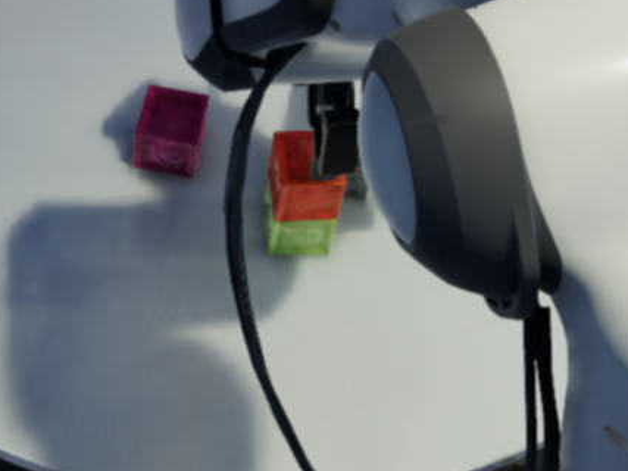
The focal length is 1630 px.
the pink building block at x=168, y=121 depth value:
1.39 m
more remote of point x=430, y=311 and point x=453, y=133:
Point x=430, y=311
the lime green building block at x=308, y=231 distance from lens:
1.37 m
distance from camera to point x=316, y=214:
1.35 m
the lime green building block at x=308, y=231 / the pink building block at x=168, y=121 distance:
0.15 m
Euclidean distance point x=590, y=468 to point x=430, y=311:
0.76 m
